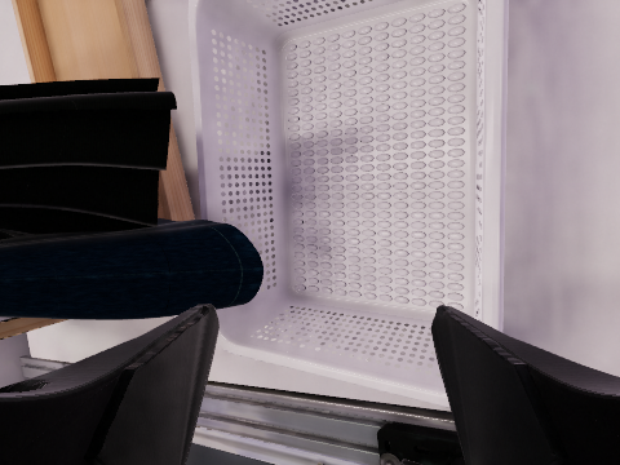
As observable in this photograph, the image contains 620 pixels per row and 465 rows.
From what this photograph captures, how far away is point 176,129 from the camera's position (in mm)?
545

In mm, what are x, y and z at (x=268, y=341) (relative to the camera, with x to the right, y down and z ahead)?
(-39, 102, 395)

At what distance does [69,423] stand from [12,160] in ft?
0.798

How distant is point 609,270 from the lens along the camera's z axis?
0.301m

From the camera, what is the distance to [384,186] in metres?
0.391

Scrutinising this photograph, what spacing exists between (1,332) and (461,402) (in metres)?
0.477

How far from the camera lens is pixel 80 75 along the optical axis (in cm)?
63.7

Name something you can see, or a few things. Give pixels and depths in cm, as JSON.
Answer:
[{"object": "white plastic basket", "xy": [404, 212], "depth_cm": 38.3}]

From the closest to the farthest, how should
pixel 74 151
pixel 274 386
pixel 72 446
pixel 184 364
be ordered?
pixel 72 446
pixel 184 364
pixel 74 151
pixel 274 386

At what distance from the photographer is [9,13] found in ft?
2.436

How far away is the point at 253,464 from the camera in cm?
53.5

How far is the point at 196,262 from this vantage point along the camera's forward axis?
1.093ft

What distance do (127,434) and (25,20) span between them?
779 millimetres

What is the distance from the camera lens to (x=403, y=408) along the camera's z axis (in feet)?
1.382

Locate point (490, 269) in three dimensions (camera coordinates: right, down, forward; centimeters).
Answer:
(11.5, 2.3, 26.3)

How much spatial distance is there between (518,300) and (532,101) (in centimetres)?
15.8

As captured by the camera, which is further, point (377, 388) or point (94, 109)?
point (377, 388)

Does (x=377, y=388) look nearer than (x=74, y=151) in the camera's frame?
No
